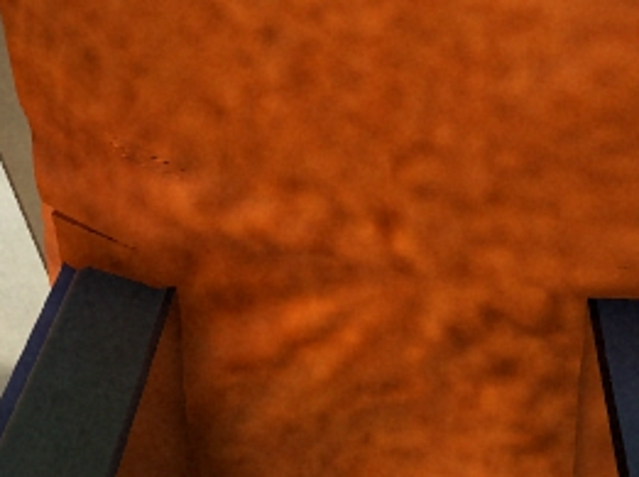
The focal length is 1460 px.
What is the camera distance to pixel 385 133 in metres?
0.08

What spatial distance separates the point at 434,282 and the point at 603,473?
0.050 feet

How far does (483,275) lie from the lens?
0.260 feet

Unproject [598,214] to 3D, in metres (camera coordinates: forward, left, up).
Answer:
(0.076, -0.015, 0.001)

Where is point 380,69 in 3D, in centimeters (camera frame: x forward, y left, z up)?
(7.4, -0.3, 0.9)

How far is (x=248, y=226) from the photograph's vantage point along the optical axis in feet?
0.26

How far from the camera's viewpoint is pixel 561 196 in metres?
0.08

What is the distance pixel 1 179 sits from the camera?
1099mm

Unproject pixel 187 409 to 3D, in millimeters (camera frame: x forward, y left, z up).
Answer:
(85, 8, -10)

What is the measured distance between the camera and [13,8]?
79 mm

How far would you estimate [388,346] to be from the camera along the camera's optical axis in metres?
0.08

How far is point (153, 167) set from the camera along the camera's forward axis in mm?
79

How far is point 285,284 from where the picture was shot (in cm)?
8.2

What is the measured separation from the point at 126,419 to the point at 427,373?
2.0cm
